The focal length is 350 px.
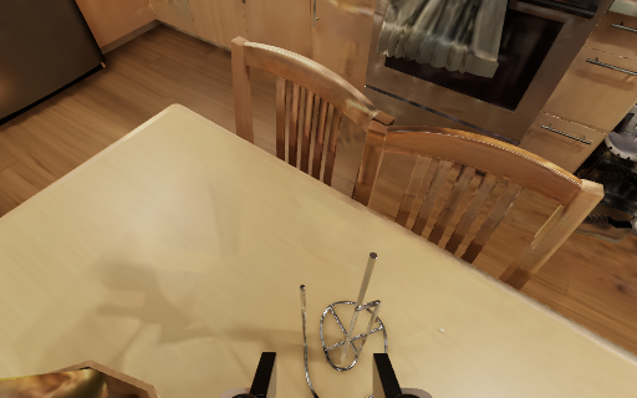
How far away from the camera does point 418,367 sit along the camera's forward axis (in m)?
0.508

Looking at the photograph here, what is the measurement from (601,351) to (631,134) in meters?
1.318

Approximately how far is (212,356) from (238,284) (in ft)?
0.374

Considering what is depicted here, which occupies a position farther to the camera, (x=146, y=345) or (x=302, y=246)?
(x=302, y=246)

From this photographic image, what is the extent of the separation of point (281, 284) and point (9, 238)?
1.634 feet

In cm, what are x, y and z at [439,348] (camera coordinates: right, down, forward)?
(18.1, 22.4, 52.4)

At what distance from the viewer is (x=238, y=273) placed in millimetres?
593

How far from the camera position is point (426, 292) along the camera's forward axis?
576 mm

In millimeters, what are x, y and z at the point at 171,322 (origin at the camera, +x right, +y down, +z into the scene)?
(-227, 191, 541)

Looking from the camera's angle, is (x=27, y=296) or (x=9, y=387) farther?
(x=27, y=296)

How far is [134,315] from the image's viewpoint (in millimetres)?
547

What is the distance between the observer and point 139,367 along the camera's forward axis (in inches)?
19.79

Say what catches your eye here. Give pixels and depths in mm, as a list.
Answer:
- paper towel holder (373, 314): 377 mm

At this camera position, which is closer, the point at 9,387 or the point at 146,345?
the point at 9,387

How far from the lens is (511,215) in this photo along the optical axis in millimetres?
1607

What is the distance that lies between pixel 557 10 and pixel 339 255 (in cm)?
107.6

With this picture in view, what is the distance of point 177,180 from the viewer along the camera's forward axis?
0.712 m

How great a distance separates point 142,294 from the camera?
22.37 inches
